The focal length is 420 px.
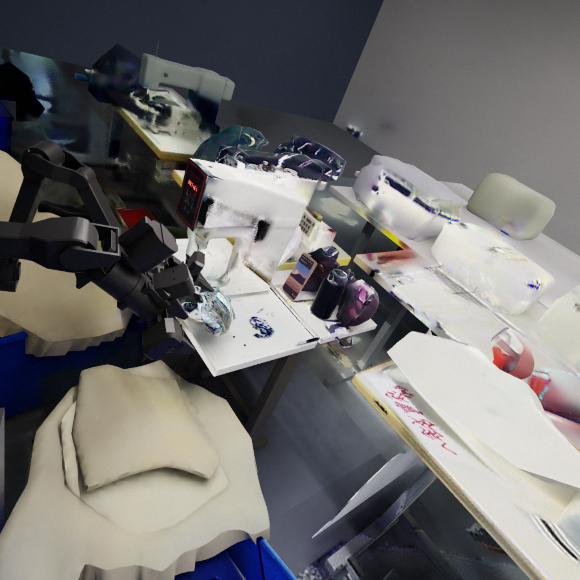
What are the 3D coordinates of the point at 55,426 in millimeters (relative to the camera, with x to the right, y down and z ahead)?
(-593, 344, 1065)

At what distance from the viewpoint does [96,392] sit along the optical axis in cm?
113.0

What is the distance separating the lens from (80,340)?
1.446 meters

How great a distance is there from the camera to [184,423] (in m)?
1.154

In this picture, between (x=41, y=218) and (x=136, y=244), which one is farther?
(x=41, y=218)

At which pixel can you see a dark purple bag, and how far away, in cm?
[353, 302], 141.3 cm

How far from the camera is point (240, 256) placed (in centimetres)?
134.5

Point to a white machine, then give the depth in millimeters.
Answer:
(216, 193), 1089 millimeters

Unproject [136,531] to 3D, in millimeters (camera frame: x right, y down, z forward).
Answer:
(-351, 552, 963)

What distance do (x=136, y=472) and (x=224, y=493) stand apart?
249 mm

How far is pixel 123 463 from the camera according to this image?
1.000 meters

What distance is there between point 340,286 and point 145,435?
0.741 meters

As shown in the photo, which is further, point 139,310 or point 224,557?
point 224,557

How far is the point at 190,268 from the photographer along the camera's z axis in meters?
1.041

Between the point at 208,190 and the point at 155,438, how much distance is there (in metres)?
0.644

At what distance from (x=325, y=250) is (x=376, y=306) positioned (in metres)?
0.275

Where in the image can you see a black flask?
(325,311)

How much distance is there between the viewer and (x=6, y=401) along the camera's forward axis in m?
1.508

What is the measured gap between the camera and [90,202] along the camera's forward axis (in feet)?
3.080

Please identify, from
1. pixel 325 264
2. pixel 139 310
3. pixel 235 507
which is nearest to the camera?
pixel 139 310
